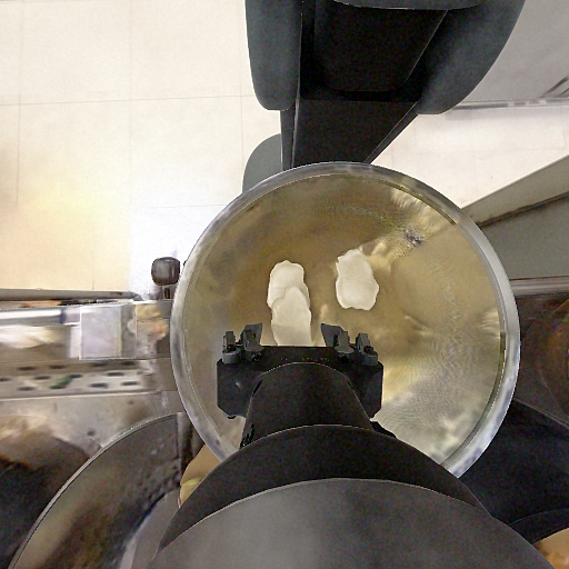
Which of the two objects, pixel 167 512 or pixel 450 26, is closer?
pixel 450 26

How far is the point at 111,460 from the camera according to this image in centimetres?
25.9

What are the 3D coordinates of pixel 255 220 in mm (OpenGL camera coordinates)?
(-28, 61, -200)

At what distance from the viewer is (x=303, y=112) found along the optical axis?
29.0cm

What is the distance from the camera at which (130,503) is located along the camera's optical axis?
282 millimetres

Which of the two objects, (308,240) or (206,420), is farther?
(308,240)

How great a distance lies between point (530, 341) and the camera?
317mm

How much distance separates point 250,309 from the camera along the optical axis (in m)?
0.263

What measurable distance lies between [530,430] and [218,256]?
416mm

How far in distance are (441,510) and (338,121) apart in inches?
15.51

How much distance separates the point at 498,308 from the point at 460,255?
0.178 feet

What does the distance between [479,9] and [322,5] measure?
149mm

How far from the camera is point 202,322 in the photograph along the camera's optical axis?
194 millimetres

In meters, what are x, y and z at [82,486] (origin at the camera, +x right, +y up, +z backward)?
(-0.235, -0.235, -0.243)

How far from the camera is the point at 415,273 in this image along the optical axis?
9.76 inches

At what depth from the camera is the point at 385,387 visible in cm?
25.5

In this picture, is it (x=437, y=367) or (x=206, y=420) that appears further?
(x=437, y=367)
